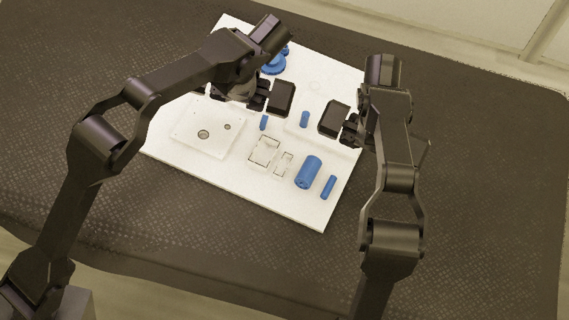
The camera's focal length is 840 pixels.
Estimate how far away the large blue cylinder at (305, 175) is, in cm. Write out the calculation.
True size: about 6.6 cm
Edge pixels: (299, 188), (316, 156)
Size in pixels = sqrt((316 - 299)^2 + (188 - 156)^2) = 36 px
Distance from the camera = focal length * true size / size in pixels = 840 * 6.6 / 36 = 154.0 cm
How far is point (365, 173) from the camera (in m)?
1.588
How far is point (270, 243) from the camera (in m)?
1.481
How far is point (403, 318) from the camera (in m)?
1.439
